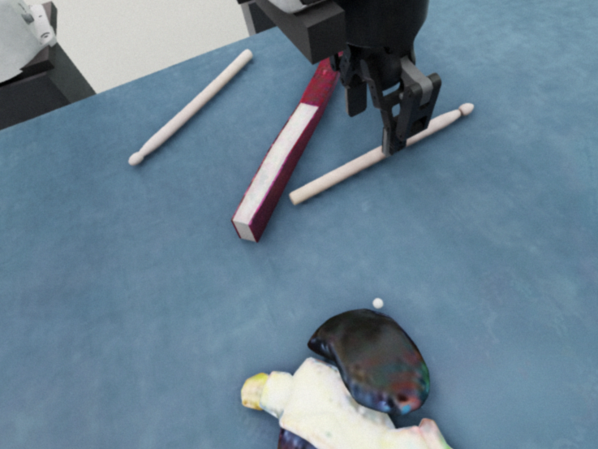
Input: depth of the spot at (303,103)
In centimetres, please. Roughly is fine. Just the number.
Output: 48
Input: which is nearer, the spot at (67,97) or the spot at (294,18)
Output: spot at (294,18)
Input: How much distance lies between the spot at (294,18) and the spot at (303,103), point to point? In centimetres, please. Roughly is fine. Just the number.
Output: 25
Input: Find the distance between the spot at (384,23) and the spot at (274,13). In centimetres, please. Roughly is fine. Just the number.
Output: 7
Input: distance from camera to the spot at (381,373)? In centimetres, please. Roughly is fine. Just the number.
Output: 27
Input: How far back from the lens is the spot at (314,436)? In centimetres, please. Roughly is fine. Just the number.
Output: 26
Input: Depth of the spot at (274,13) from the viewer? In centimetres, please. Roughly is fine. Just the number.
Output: 26
